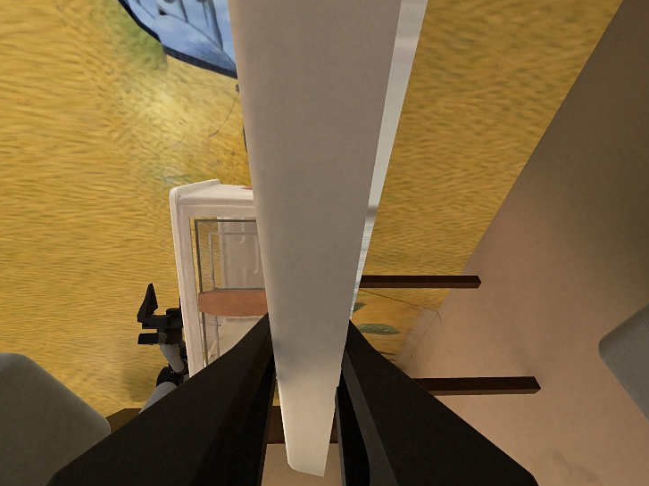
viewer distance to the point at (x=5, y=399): 19.1 cm
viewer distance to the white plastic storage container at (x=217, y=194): 60.9 cm
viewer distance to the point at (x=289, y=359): 9.0 cm
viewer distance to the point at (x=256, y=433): 8.7 cm
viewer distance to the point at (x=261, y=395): 9.3 cm
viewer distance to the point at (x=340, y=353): 8.3 cm
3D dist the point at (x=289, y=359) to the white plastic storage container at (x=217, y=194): 57.5 cm
